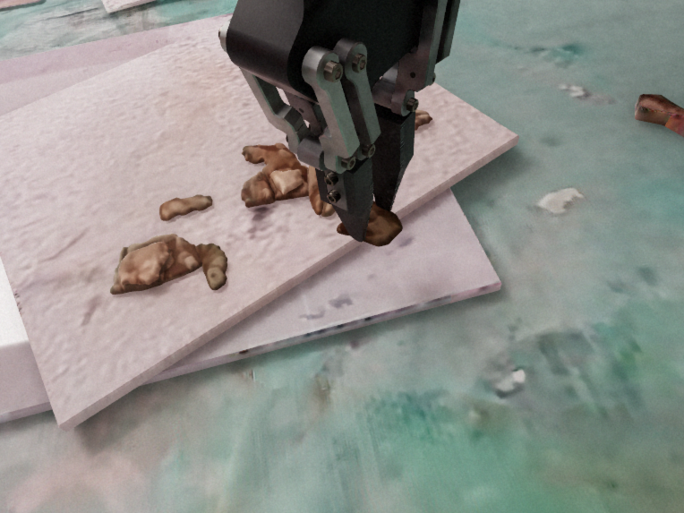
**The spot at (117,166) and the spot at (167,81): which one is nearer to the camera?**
spot at (117,166)

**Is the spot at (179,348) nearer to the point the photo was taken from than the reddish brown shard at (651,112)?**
Yes

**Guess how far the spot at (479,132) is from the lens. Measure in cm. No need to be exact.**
32

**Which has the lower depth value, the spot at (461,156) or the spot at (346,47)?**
spot at (346,47)

